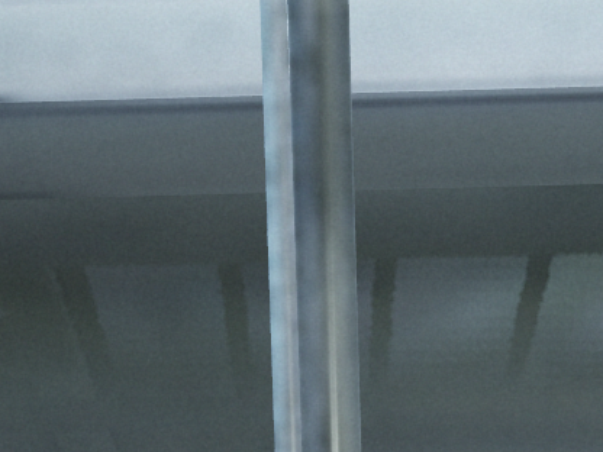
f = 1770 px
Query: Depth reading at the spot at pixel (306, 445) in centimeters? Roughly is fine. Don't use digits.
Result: eight centimetres
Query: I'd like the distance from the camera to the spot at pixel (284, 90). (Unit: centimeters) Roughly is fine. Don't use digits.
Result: eighteen centimetres
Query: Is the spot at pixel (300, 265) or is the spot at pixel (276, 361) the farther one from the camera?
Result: the spot at pixel (276, 361)
